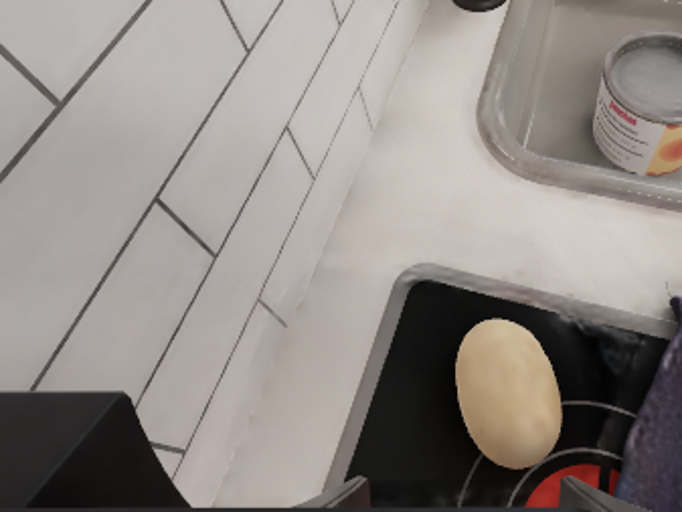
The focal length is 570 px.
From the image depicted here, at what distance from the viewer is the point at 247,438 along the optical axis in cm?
23.4

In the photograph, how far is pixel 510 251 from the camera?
0.770 feet

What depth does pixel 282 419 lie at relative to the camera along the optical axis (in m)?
0.233

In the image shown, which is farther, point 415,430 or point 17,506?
point 415,430

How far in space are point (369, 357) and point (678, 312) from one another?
0.118 m

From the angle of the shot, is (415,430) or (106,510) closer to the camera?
(106,510)

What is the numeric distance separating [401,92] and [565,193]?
99mm

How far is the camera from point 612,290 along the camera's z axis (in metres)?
0.218

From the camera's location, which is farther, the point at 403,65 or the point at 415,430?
the point at 403,65

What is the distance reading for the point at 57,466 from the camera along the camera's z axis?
0.050 metres

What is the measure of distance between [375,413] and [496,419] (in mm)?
53

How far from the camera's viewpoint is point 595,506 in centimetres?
10.9

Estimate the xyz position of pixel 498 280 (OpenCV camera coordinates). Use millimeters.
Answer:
(66, 9, 228)

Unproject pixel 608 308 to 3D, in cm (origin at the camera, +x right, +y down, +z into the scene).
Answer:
(10.5, 2.1, 21.2)

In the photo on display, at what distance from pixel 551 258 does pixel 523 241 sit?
0.045 ft

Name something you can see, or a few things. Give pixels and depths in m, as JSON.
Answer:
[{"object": "tin can", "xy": [662, 154], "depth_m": 0.274}, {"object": "egg-shaped toy", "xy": [521, 385], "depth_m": 0.181}]

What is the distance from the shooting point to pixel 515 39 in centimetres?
27.2

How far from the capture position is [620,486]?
18.6 cm
